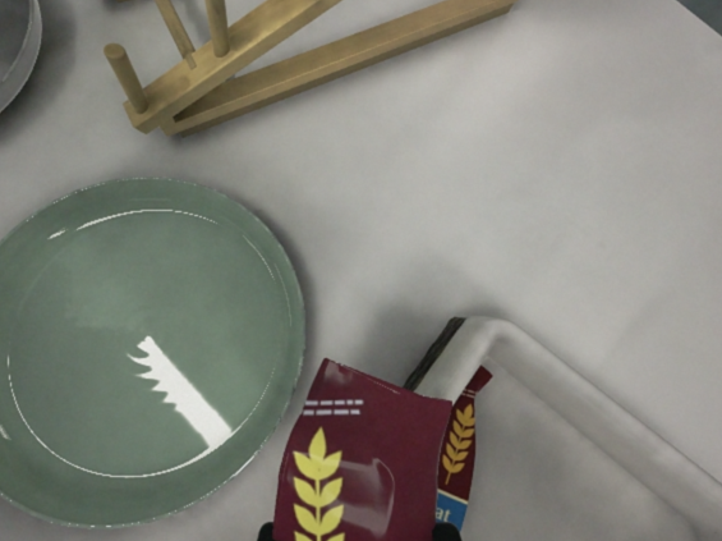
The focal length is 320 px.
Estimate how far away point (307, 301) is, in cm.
20.2
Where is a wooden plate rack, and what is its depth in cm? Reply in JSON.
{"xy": [184, 104], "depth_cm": 18.7}
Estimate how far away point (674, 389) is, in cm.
21.0
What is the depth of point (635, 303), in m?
0.220
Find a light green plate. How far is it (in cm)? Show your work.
Pixel: (76, 354)
Endpoints: (6, 235), (241, 470)
Span in pixels = √((241 − 6)² + (470 − 235)²) = 332 px
True span ≈ 18.3 cm
Distance = focal length × true span / span in pixels = 320 × 18.3 / 332 = 17.6 cm
